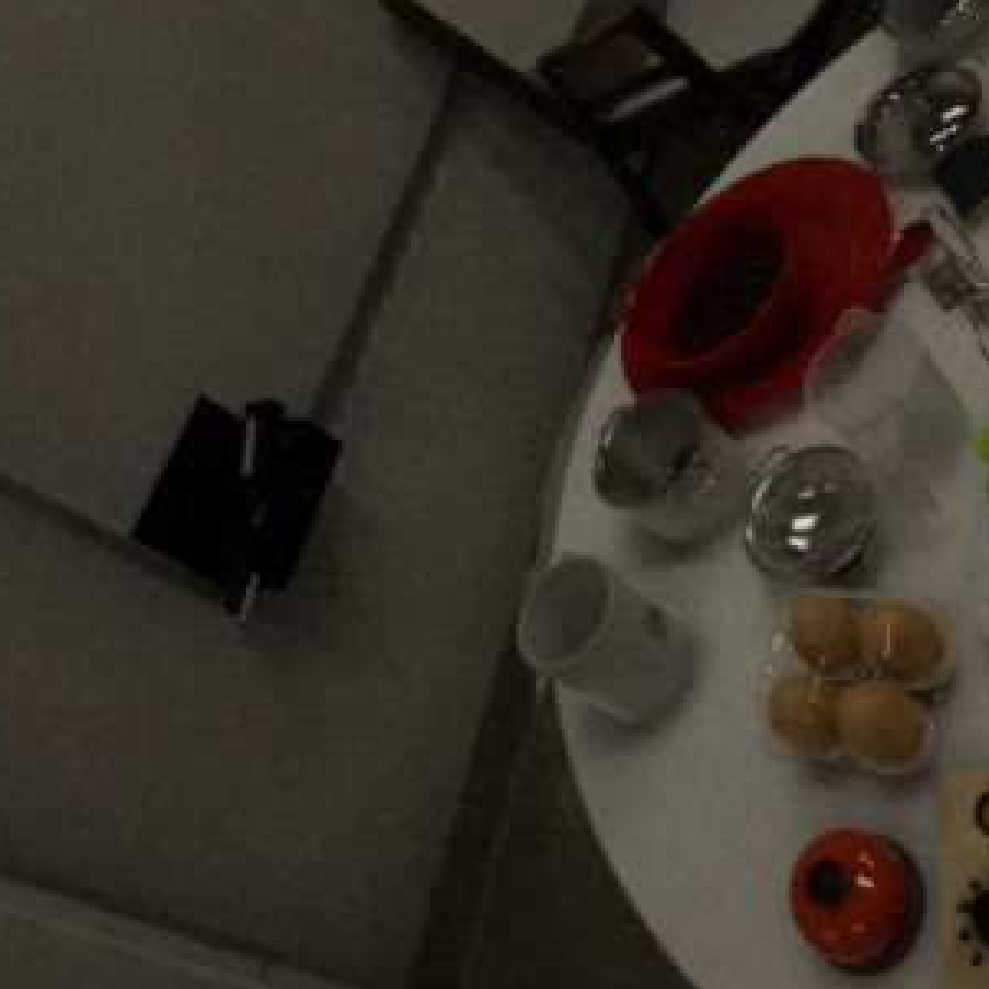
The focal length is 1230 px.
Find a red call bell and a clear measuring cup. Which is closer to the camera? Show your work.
Red call bell: at (846, 911), depth ≈ 62.9 cm
Clear measuring cup: at (872, 369), depth ≈ 82.2 cm
Depths: 62.9 < 82.2
Closer to the camera: red call bell
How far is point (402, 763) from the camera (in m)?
1.73
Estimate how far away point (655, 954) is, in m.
1.56
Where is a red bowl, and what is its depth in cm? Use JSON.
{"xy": [652, 340], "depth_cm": 99.6}
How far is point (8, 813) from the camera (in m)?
1.32
